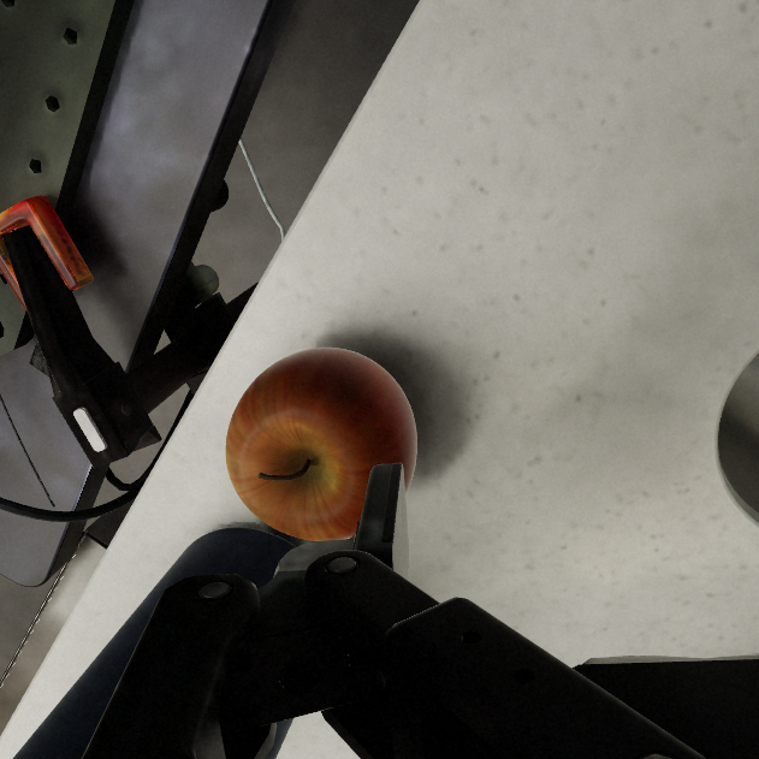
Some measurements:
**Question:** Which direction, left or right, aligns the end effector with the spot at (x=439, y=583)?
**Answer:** left

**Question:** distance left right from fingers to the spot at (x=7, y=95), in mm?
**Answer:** left: 197 mm

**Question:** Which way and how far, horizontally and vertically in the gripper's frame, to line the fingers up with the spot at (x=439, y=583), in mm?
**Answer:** left: 32 mm, down: 103 mm

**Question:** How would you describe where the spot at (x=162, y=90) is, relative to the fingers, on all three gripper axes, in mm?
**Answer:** left: 139 mm, up: 82 mm, forward: 163 mm

